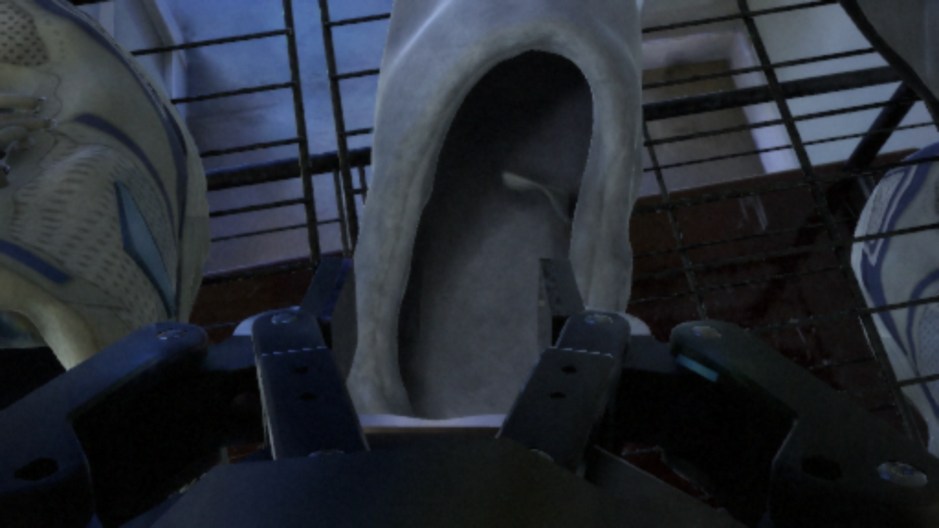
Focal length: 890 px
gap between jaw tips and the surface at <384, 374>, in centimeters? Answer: 7.8 cm from the fingertips.
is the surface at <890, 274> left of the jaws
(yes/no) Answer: No
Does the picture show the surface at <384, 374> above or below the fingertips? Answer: In the picture, the surface at <384, 374> is below the fingertips.
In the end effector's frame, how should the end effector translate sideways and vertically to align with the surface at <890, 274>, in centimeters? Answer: It's 23.6 cm right and 8.9 cm down.
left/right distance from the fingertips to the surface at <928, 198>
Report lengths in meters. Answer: Maybe 0.263 m right.
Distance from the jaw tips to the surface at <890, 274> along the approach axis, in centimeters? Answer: The surface at <890, 274>: 26.3 cm.
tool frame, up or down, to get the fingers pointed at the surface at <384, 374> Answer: It's down.
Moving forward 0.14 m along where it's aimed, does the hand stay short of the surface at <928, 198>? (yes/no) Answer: Yes
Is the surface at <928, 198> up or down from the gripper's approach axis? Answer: Move down.
